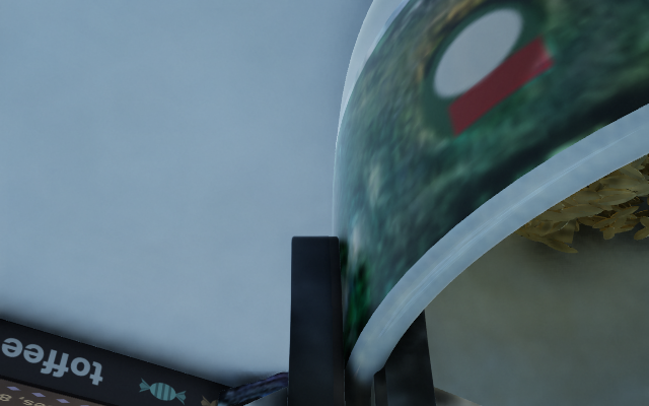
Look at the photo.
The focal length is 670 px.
pixel (623, 397) observed depth (cm) = 14.9
pixel (312, 83) compared to pixel (379, 60), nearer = pixel (379, 60)
sensor-to-pixel (361, 70) distance (cm) = 10.5
Euclidean distance pixel (312, 83) to pixel (270, 160) (cm) = 2.7
